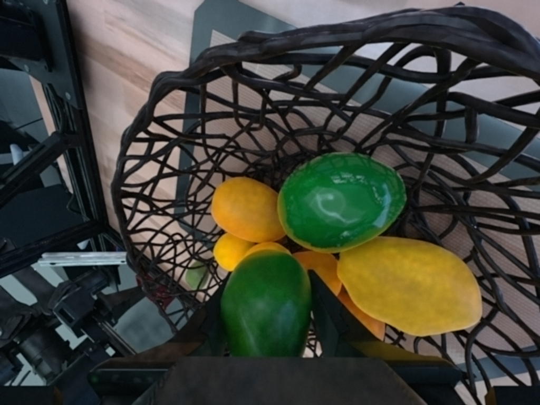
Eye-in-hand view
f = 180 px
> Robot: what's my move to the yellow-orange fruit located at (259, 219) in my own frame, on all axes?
10 millimetres to the left; 29 millimetres up; 35 millimetres forward.
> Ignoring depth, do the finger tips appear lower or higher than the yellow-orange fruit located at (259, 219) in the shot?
Lower.
